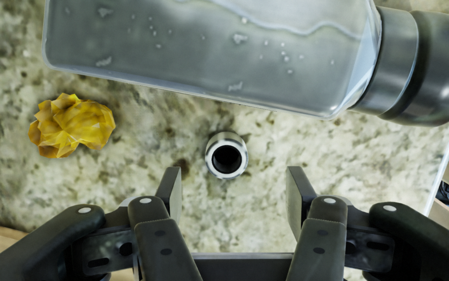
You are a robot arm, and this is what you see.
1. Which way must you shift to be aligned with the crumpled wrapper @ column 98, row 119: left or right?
Left
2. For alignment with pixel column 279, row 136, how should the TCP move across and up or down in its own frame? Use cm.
Right: 2.7 cm, then up: 1.2 cm
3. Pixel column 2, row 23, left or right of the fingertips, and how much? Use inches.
Left: 4.7 in
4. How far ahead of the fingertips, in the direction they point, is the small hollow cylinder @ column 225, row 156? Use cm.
About 3.5 cm
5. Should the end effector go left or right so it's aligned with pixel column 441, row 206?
Right
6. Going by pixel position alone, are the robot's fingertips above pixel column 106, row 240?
Yes
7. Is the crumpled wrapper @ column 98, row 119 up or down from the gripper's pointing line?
Up
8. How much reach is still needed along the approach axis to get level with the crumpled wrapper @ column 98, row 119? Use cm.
About 2.6 cm
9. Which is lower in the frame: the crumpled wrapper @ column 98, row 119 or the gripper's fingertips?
The gripper's fingertips
